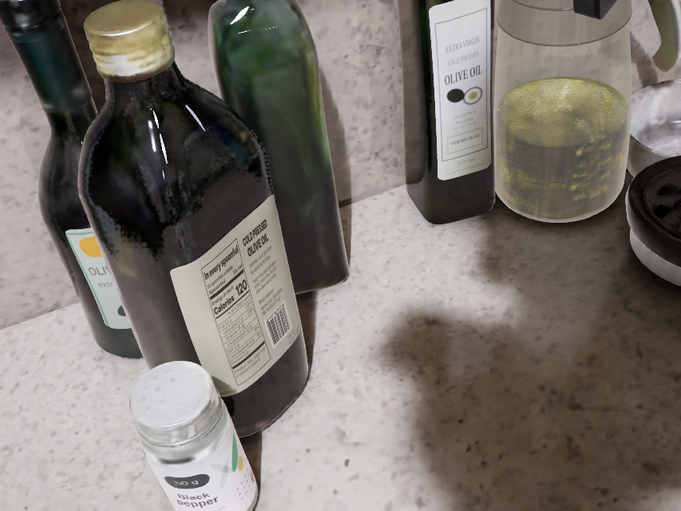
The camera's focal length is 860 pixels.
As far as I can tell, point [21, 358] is 58 cm from the camera.
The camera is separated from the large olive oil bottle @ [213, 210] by 40 cm.
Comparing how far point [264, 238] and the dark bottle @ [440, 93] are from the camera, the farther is the dark bottle @ [440, 93].
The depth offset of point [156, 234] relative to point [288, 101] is -10 cm.
